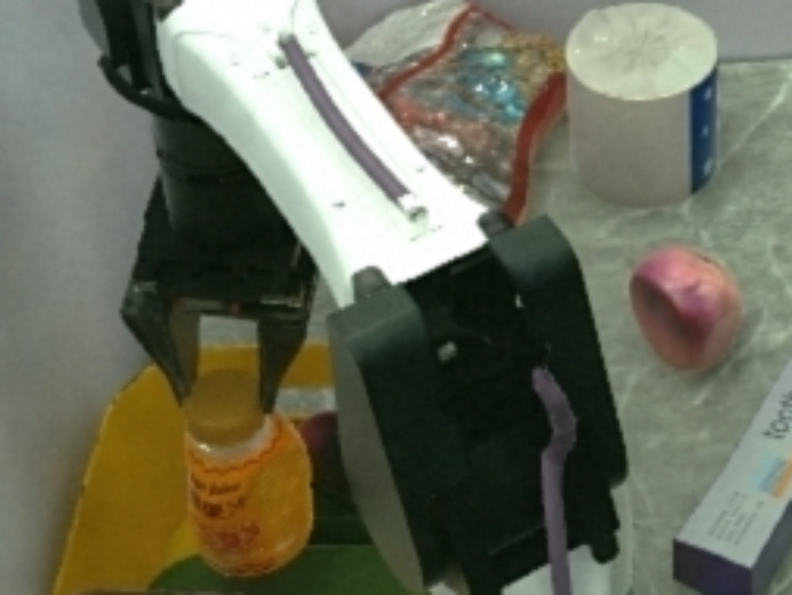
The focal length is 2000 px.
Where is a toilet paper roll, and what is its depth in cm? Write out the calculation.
Pixel: (649, 139)
Endpoints: (641, 3), (641, 209)
Size in the image = 209 - 3 = 206 px
True size ≈ 14.5 cm
Depth = focal length × true size / size in the image = 2000 × 14.5 / 206 = 140.8 cm
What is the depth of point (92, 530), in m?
1.078
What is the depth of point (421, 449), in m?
0.709
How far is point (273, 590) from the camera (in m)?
1.117
